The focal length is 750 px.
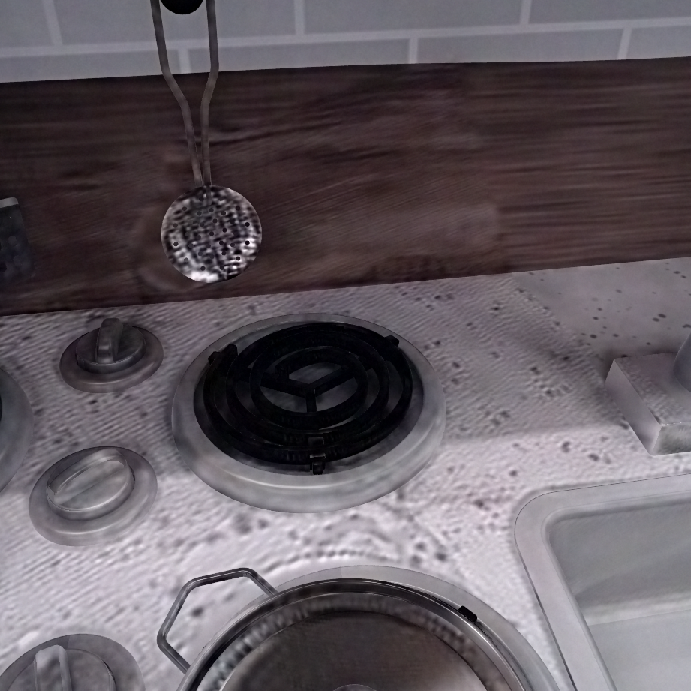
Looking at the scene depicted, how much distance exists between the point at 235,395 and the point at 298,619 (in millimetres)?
144

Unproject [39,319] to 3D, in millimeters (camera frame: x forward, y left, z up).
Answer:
(433, 178, 15)

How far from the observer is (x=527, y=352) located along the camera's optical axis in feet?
1.341

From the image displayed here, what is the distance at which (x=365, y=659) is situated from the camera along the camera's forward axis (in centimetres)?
21.5

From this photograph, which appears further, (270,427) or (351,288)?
(351,288)

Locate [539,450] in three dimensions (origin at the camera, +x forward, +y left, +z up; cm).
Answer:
(35.1, -9.1, -4.9)

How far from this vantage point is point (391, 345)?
384mm

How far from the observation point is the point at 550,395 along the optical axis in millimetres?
381

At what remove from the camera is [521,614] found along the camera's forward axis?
0.929 feet

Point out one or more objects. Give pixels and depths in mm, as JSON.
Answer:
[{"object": "silver metal pot", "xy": [193, 674], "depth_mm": 213}, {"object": "hanging skimmer ladle", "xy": [205, 194], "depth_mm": 350}, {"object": "stove knob", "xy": [97, 483], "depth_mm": 319}]

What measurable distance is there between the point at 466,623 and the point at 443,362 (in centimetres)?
19.3

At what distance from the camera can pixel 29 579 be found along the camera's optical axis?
295 mm

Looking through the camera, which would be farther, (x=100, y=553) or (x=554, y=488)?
(x=554, y=488)

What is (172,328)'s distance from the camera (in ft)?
1.397

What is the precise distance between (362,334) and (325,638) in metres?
0.196

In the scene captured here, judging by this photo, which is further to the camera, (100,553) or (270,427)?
(270,427)

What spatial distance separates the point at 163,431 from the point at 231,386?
0.040 meters

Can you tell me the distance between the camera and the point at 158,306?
0.443m
